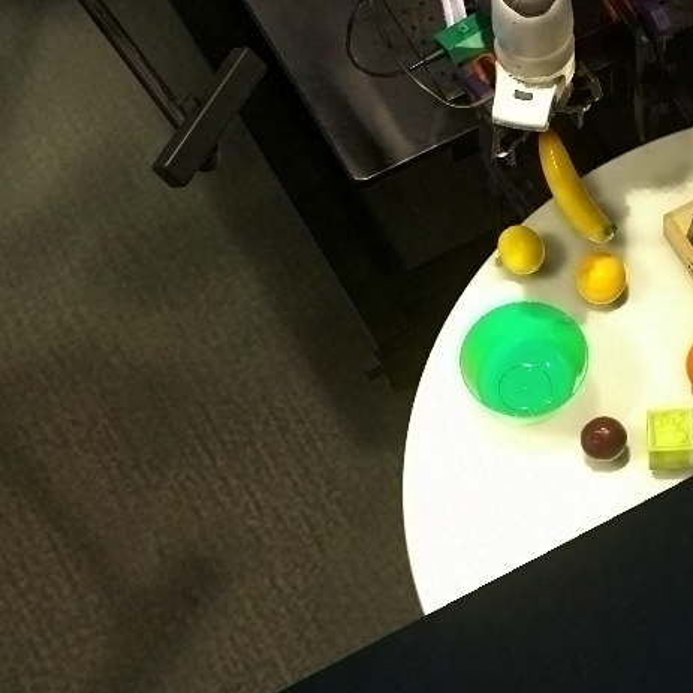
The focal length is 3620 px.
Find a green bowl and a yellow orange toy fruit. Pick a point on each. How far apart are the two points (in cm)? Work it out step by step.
Green bowl: pixel (530, 379), depth ≈ 429.4 cm
Yellow orange toy fruit: pixel (603, 288), depth ≈ 429.7 cm
Gap across the image ≈ 13.9 cm
Depth gap = 429.7 - 429.4 = 0.3 cm
Total distance = √(gap across the image² + depth gap²) = √(13.9² + 0.3²) = 13.9 cm
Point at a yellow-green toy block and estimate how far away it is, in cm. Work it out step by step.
Position in the image: (672, 433)
Edges: (671, 408), (671, 468)
Span in the image = 468 - 408 = 60 px
True span ≈ 7.3 cm
Distance = focal length × true span / span in the image = 3620 × 7.3 / 60 = 440.4 cm
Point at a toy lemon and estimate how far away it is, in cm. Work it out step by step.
Position in the image: (524, 240)
Edges: (521, 226), (521, 273)
Span in the image = 273 - 226 = 47 px
True span ≈ 5.7 cm
Distance = focal length × true span / span in the image = 3620 × 5.7 / 47 = 439.0 cm
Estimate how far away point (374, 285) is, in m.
5.081
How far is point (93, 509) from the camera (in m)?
5.058
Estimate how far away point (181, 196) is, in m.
5.272
